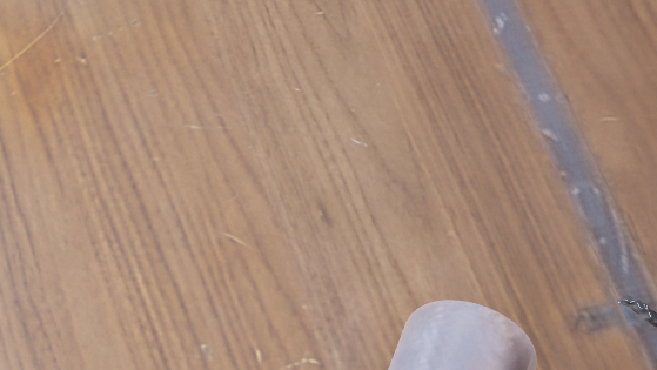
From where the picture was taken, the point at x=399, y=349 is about 101.7 cm away.
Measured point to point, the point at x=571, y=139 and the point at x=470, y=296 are 11.5 cm apart.
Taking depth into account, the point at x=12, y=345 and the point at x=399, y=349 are 17.6 cm apart.
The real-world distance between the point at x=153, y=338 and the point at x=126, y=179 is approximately 9.0 cm.
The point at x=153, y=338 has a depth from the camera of 104.7 cm.
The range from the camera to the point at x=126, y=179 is 109.5 cm.
